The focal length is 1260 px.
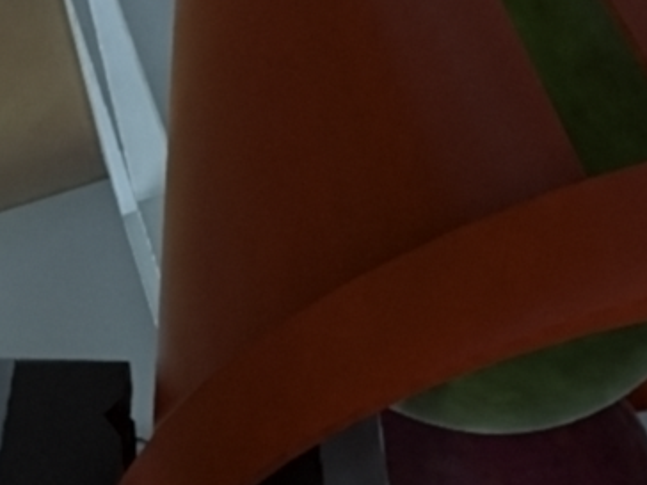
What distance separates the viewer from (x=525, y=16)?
13.2 centimetres

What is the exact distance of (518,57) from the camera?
2.99 inches

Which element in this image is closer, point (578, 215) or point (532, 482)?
point (578, 215)

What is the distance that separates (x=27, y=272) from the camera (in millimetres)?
1147

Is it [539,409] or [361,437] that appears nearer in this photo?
[361,437]

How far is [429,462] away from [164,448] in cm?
14.1

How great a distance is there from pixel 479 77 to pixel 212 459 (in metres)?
0.027

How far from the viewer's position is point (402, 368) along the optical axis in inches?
2.44

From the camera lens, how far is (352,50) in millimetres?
81

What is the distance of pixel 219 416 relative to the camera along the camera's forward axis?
69mm

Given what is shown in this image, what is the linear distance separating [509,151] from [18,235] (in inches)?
45.10

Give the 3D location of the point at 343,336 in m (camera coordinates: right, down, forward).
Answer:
(0.001, 0.005, 0.064)

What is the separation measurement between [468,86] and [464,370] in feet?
0.067

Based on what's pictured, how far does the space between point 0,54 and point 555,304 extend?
41.31 inches

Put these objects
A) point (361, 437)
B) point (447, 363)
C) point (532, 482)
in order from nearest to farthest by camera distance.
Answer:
point (447, 363) < point (361, 437) < point (532, 482)

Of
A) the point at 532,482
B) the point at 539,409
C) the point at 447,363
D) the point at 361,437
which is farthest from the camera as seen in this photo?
the point at 532,482

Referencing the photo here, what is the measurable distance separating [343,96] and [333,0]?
0.034 ft

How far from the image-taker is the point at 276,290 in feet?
0.237

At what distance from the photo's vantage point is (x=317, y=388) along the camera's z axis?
0.211 feet

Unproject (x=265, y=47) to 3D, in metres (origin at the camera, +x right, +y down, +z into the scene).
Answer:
(-0.004, -0.014, 0.088)

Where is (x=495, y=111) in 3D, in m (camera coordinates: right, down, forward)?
(0.010, -0.008, 0.073)

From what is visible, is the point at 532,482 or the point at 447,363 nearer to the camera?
the point at 447,363

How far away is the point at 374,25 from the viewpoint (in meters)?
0.082
